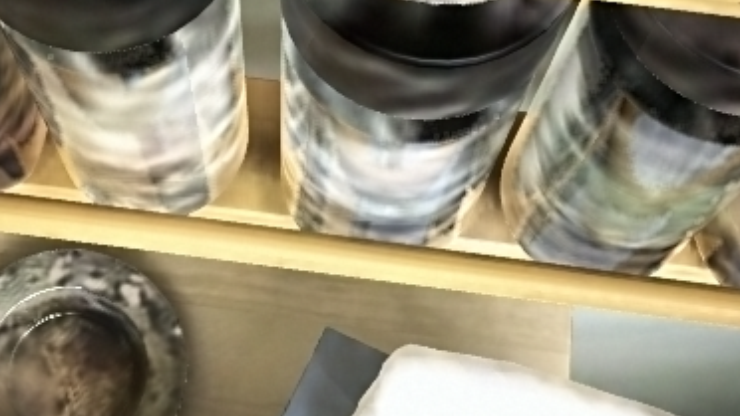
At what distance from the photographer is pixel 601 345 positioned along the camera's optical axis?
684mm

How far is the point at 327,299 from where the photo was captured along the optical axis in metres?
0.497

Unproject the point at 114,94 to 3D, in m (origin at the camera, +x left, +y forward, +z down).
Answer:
(0.043, 0.219, -0.019)

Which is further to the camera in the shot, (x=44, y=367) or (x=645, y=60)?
(x=44, y=367)

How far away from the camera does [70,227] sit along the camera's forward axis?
247 millimetres

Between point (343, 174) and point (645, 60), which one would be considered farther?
point (343, 174)

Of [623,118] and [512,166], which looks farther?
[512,166]

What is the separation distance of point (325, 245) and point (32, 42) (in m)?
0.070

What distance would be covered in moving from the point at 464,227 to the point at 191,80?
9.3cm

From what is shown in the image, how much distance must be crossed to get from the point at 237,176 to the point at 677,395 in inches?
21.61

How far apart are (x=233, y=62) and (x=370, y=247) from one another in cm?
4.4

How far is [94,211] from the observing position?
0.812 ft

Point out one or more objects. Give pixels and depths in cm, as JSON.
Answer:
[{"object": "small metal dish", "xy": [60, 349], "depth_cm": 48.2}]

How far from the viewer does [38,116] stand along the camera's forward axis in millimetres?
282

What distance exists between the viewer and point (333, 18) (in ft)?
0.604

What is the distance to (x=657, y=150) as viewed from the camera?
21.3 cm

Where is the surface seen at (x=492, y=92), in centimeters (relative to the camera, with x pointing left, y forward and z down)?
(-1.9, 19.8, -1.8)

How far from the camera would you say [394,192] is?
0.237 metres
